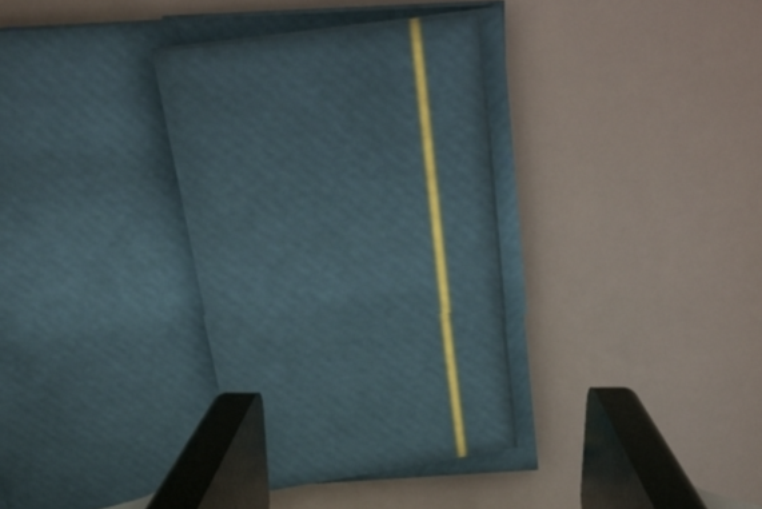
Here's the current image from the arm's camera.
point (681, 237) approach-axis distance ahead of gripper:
10 centimetres.
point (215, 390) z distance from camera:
21 centimetres.
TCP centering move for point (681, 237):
Right 7 centimetres / up 1 centimetre.
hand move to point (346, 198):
Left 2 centimetres / up 2 centimetres / forward 9 centimetres.
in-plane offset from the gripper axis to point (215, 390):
The gripper should go 6 centimetres left and 4 centimetres down.
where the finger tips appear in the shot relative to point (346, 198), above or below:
Below.
